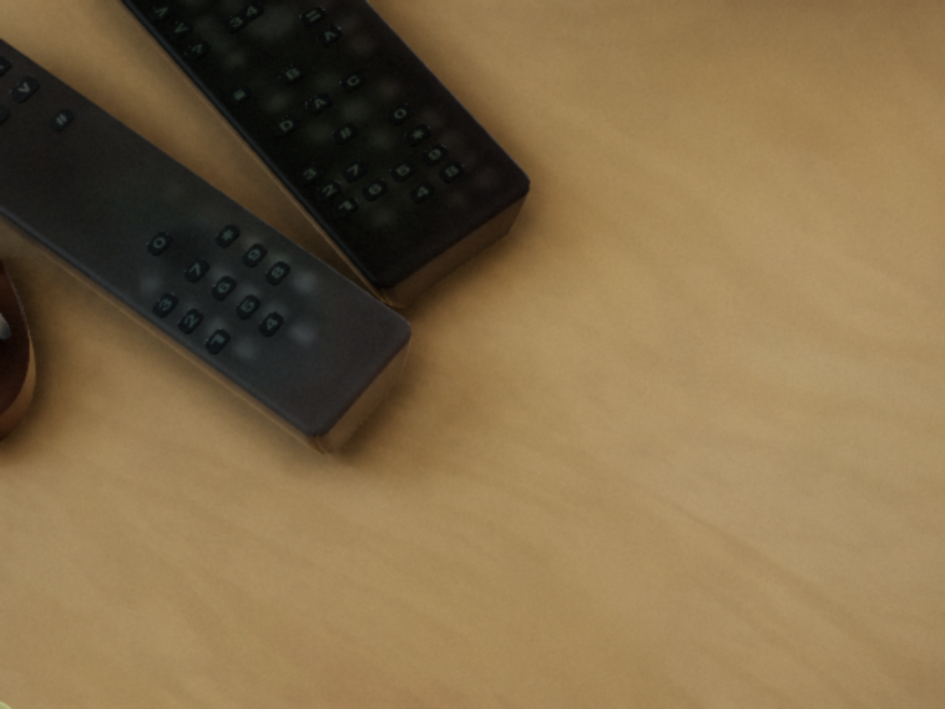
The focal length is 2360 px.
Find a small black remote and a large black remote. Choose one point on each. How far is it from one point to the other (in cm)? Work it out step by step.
Small black remote: at (164, 278), depth: about 65.0 cm
Large black remote: at (420, 179), depth: about 67.2 cm
Offset in the image plane: about 7.6 cm
Depth offset = 67.2 - 65.0 = 2.2 cm
Total distance = sqrt(offset in the image plane^2 + depth offset^2) = sqrt(7.6^2 + 2.2^2) = 7.9 cm
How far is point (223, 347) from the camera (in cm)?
64.1
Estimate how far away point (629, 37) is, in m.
0.725
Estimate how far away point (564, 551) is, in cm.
65.0
